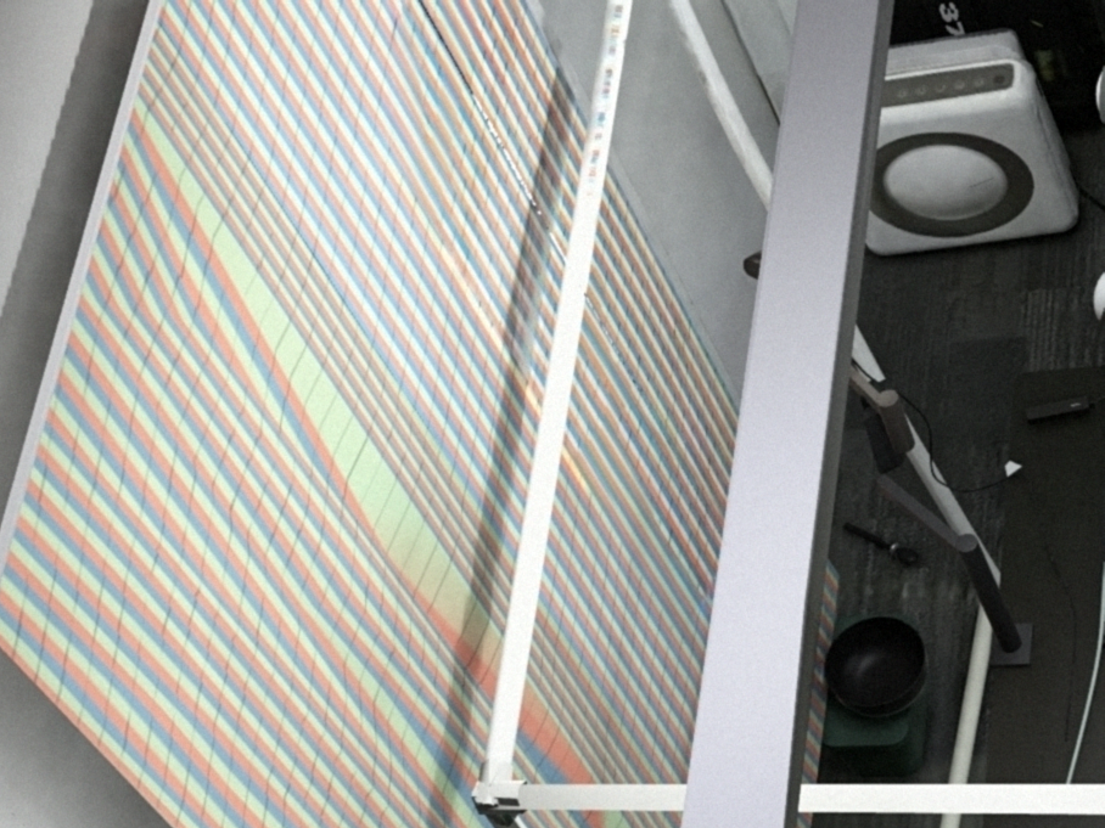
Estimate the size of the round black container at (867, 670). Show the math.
True size: about 18.6 cm
Edge pixels: (841, 702), (914, 629)
Size in the image = sqrt((914 - 841)^2 + (702 - 629)^2) = 103 px
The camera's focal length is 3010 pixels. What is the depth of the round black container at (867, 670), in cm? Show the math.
Depth = focal length * true size / size in the image = 3010 * 18.6 / 103 = 543.6 cm
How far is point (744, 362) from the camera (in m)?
5.755
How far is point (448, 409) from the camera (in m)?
3.892
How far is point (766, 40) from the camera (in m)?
5.806
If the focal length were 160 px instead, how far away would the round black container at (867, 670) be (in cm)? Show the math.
Depth = focal length * true size / size in the image = 160 * 18.6 / 103 = 28.9 cm
